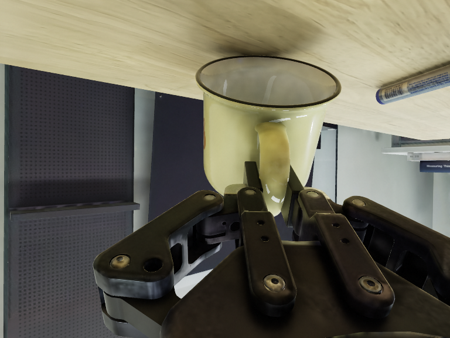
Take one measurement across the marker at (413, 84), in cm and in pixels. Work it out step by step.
Actual span ≈ 1.8 cm
Edges: (411, 77), (417, 95)
Span in the image = √((417 - 411)² + (95 - 77)²) = 19 px
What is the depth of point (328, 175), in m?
1.563
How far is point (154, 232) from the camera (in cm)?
9.8
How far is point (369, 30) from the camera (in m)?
0.185
